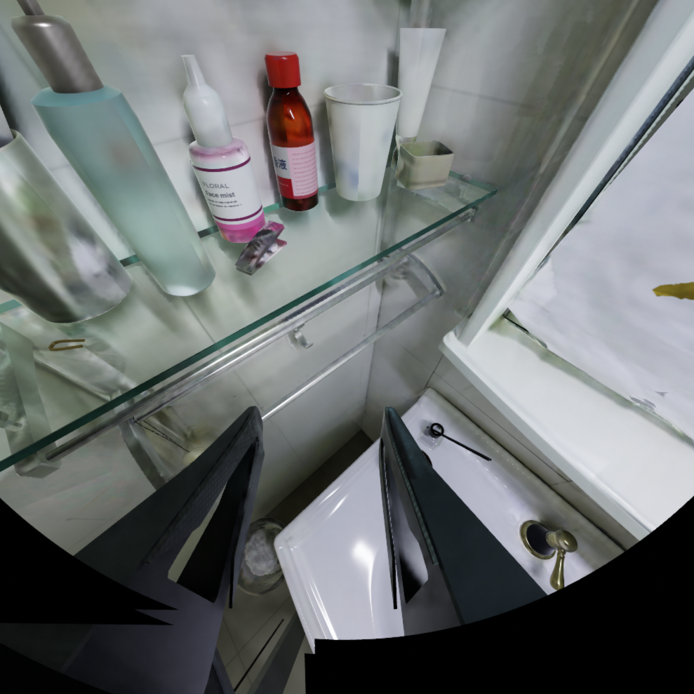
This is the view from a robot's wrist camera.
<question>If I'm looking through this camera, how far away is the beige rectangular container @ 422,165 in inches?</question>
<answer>10.7 inches</answer>
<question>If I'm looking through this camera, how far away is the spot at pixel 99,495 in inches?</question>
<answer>15.2 inches</answer>
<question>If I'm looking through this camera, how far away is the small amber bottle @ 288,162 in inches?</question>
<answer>8.8 inches</answer>
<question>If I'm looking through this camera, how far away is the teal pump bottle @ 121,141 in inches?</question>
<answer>4.7 inches</answer>
